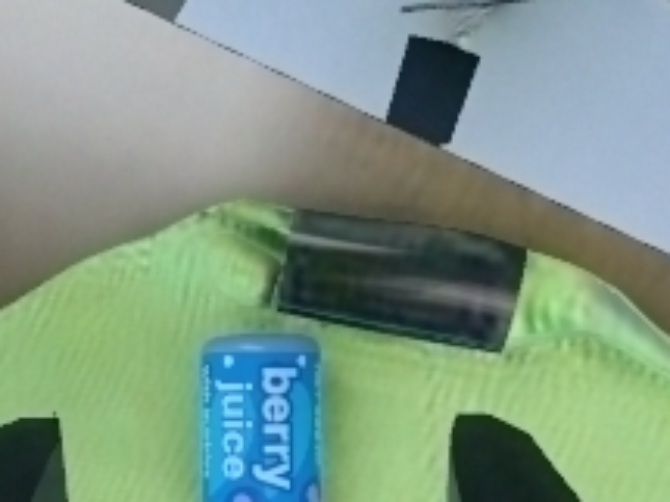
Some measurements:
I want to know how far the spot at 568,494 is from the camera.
14.3cm.
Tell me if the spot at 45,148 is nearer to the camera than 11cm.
No.
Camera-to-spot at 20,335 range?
22.0cm.
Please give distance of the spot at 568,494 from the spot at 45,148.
12.8cm.
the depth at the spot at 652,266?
22.7cm.
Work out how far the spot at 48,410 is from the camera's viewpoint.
21.9cm.
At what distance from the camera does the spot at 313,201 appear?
22.7cm.
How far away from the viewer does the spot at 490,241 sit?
21.6cm.
